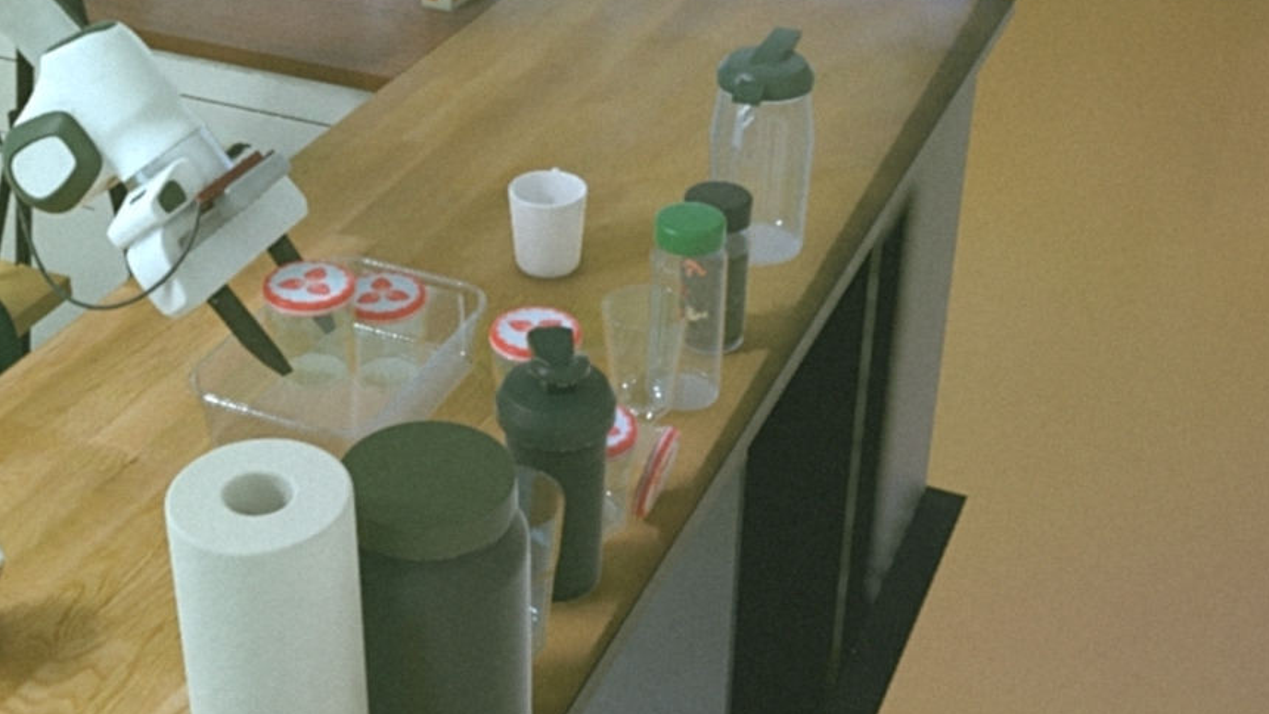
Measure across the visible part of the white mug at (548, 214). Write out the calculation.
True size ~ 11.5 cm
Edges: (548, 171), (548, 277)
Size in the image = 277 - 171 = 106 px
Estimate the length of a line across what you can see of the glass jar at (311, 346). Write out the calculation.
True size ~ 6.5 cm
Edges: (279, 348), (352, 345)
Size in the image = sqrt((352 - 279)**2 + (348 - 345)**2) = 73 px
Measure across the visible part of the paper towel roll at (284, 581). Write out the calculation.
True size ~ 11.1 cm
Edges: (175, 589), (358, 577)
Size in the image = sqrt((358 - 175)**2 + (589 - 577)**2) = 183 px
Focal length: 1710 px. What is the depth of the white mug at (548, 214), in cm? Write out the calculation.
Distance from the camera = focal length * true size / size in the image = 1710 * 11.5 / 106 = 185.5 cm
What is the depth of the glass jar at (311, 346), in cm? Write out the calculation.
Distance from the camera = focal length * true size / size in the image = 1710 * 6.5 / 73 = 152.3 cm
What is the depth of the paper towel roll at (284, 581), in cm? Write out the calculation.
Distance from the camera = focal length * true size / size in the image = 1710 * 11.1 / 183 = 103.7 cm
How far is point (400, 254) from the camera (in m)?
1.862
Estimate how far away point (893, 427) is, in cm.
250.1
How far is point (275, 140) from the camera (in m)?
2.466
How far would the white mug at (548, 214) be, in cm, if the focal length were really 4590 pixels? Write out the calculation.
Distance from the camera = focal length * true size / size in the image = 4590 * 11.5 / 106 = 498.0 cm
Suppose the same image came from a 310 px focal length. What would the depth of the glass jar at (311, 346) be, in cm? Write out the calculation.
Distance from the camera = focal length * true size / size in the image = 310 * 6.5 / 73 = 27.6 cm
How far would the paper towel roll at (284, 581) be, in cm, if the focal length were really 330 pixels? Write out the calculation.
Distance from the camera = focal length * true size / size in the image = 330 * 11.1 / 183 = 20.0 cm
